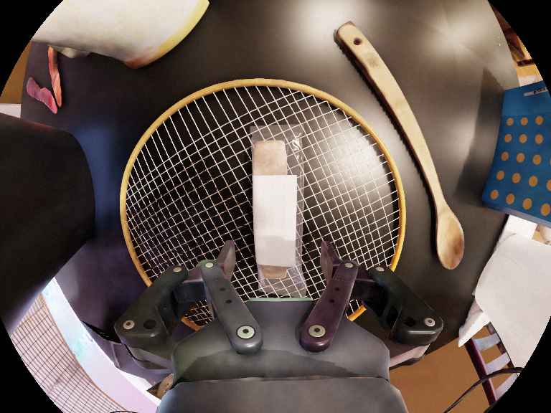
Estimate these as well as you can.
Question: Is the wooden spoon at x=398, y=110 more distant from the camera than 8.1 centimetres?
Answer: yes

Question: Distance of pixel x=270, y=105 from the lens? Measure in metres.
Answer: 0.158 metres

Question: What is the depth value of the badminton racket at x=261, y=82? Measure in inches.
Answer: 5.7 inches

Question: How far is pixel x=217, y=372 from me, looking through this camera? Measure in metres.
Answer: 0.049 metres

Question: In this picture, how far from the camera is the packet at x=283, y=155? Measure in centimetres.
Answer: 14.3 centimetres

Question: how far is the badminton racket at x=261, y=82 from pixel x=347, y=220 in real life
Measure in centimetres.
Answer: 14.4 centimetres

